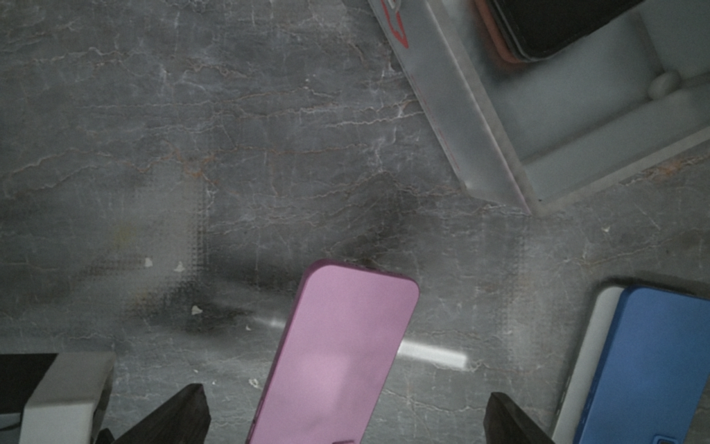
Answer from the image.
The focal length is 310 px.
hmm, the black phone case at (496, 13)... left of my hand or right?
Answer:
Right.
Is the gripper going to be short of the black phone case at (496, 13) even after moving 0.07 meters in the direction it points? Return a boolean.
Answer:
True
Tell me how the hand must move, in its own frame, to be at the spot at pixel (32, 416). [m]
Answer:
0.108 meters left, 0.017 meters down, 0.010 meters forward.
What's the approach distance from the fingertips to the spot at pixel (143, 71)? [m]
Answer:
Approximately 0.215 meters.
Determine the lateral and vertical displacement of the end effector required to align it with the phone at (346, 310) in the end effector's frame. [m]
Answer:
0.002 meters left, 0.017 meters down.
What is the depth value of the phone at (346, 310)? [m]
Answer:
Approximately 0.163 meters.
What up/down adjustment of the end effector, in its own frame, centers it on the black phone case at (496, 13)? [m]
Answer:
0.137 meters up.
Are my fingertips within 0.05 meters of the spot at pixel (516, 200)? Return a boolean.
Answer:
False
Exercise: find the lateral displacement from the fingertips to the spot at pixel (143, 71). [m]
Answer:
0.173 meters left.
